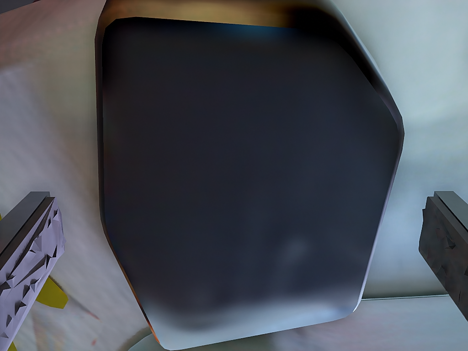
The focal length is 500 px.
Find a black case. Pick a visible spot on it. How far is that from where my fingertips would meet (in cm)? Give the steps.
Where the fingertips would meet: pixel (241, 223), depth ~ 11.9 cm
Black case: pixel (293, 160), depth ~ 10.5 cm
Ahead = object depth - fingertip depth = 10.5 - 11.9 = -1.4 cm
Right of the fingertips ~ 1.1 cm
Down from the fingertips ~ -1.5 cm
Total distance = sqrt(ahead**2 + right**2 + down**2) = sqrt((-1.4)**2 + 1.1**2 + (-1.5)**2) = 2.3 cm
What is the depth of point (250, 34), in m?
0.09
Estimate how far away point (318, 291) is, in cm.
13.7
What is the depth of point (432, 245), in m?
0.11
